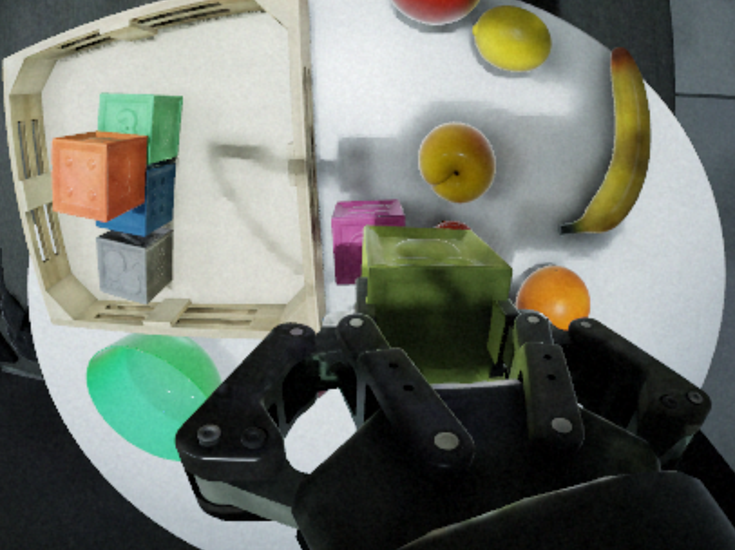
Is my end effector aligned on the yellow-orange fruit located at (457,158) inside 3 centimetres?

No.

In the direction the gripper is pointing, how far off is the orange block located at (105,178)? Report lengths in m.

0.065 metres.

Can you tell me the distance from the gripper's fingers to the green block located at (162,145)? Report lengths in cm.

24.5 centimetres.

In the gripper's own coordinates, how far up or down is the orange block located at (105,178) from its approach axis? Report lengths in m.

Up: 0.047 metres.

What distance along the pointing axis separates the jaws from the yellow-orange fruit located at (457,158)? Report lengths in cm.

11.2 centimetres.

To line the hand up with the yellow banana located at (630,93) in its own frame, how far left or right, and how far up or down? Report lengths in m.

Right: 0.206 metres and up: 0.116 metres.

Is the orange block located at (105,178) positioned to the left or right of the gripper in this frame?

Left.

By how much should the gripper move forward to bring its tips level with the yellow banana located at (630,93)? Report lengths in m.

0.133 metres.

